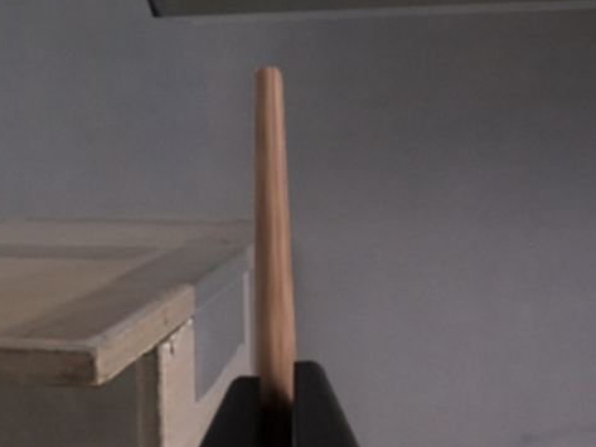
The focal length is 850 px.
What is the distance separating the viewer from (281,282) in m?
0.106

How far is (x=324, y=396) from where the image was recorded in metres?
0.091

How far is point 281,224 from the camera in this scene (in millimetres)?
106

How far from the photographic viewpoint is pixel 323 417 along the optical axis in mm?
87

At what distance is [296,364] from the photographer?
0.099m

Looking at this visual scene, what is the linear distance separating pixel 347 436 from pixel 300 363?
1.6 cm

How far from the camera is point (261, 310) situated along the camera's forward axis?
0.106 m

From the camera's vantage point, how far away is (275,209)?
10.6 cm

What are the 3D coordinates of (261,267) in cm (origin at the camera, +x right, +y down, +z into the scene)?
(-0.5, 0.5, 10.6)

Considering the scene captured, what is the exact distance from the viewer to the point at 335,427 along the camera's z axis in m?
0.085

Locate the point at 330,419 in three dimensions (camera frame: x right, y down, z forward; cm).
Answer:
(0.3, 2.0, 8.7)

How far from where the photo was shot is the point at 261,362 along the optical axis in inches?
4.19

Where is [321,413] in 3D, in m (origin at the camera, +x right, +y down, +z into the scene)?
(0.002, 0.019, 0.088)
